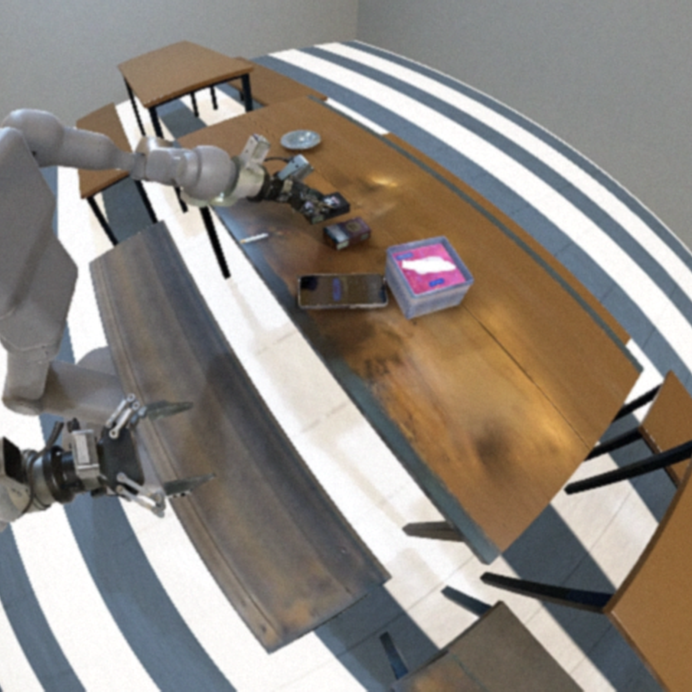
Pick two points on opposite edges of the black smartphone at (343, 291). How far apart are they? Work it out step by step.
Physical size ≈ 17.4 cm
Edges: (298, 291), (386, 291)
Size in pixels = 386 - 298 = 88 px
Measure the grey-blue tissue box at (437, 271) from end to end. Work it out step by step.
Physical size ≈ 15.5 cm
Edges: (389, 285), (464, 264)
Size in pixels = √((464 - 389)² + (285 - 264)²) = 78 px
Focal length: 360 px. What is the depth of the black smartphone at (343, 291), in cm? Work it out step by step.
Distance from the camera = focal length · physical size / size in pixels = 360 · 17.4 / 88 = 71.2 cm
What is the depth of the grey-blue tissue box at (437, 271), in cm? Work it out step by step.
Distance from the camera = focal length · physical size / size in pixels = 360 · 15.5 / 78 = 71.5 cm
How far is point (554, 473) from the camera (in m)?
0.56
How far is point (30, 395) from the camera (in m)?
0.70
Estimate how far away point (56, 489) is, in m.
0.26
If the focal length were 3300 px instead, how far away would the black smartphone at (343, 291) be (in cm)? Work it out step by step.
Distance from the camera = focal length · physical size / size in pixels = 3300 · 17.4 / 88 = 652.5 cm
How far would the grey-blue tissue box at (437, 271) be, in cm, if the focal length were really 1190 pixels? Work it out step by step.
Distance from the camera = focal length · physical size / size in pixels = 1190 · 15.5 / 78 = 236.5 cm
